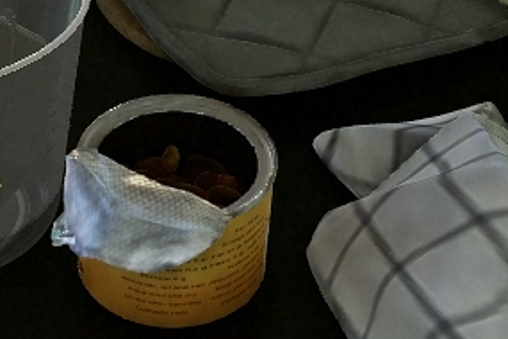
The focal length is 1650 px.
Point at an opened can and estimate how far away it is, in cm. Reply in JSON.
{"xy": [116, 225], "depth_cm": 66.0}
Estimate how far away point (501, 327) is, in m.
0.659
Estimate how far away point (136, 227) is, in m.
0.661
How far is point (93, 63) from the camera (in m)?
0.857
